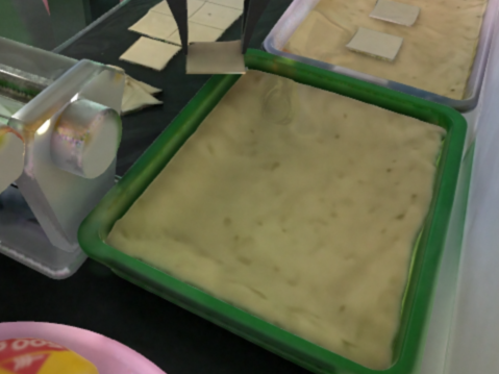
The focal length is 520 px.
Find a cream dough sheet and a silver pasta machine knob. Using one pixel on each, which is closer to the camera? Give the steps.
Cream dough sheet: at (360, 40), depth ~ 57.3 cm
Silver pasta machine knob: at (83, 120), depth ~ 29.7 cm
Compare the depths: 29.7 < 57.3
Closer to the camera: silver pasta machine knob
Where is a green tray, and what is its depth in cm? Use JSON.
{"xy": [277, 160], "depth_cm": 42.7}
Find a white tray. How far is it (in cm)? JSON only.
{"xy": [442, 49], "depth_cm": 56.9}
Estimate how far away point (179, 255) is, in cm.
34.3
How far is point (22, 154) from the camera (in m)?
0.279
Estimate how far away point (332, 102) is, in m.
0.468
